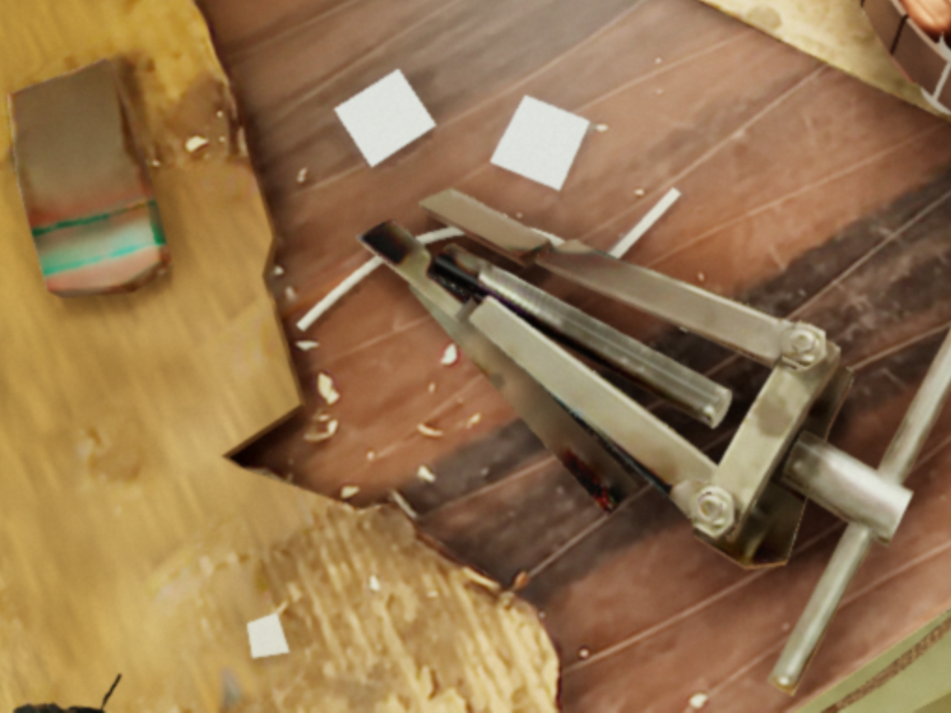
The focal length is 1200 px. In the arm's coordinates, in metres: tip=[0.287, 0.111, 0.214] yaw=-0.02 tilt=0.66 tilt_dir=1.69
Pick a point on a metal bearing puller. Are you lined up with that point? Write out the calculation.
Metal bearing puller: pixel (800, 405)
Spot straight below the gripper: (666, 672)
Error right in the image ≈ 0.028 m
Error up in the image ≈ 0.058 m
Image right, in the arm's axes = (cos(yaw), sin(yaw)) = (cos(-0.02), sin(-0.02)) = (1.000, -0.020)
Image up, in the arm's axes = (-sin(yaw), cos(yaw)) = (0.020, 1.000)
Move = error right · image right + error up · image up = 0.028 · (1.000, -0.020) + 0.058 · (0.020, 1.000) = (0.029, 0.057) m
Goal = tip + move = (0.287, 0.111) + (0.029, 0.057) = (0.316, 0.168) m
Distance to move = √(0.029² + 0.057²) = 0.064 m
Lined up (within 0.02 m)? 0.064 ≥ 0.02, so no
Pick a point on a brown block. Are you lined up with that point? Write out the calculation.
Brown block: pixel (92, 203)
Spot straight below the gripper: (666, 672)
Error right in the image ≈ -0.148 m
Error up in the image ≈ 0.105 m
Image right, in the arm's axes = (cos(yaw), sin(yaw)) = (cos(-0.02), sin(-0.02)) = (1.000, -0.020)
Image up, in the arm's axes = (-sin(yaw), cos(yaw)) = (0.020, 1.000)
Move = error right · image right + error up · image up = -0.148 · (1.000, -0.020) + 0.105 · (0.020, 1.000) = (-0.146, 0.108) m
Goal = tip + move = (0.287, 0.111) + (-0.146, 0.108) = (0.141, 0.219) m
Distance to move = √((-0.146)² + 0.108²) = 0.182 m
Lined up (within 0.02 m)? 0.182 ≥ 0.02, so no
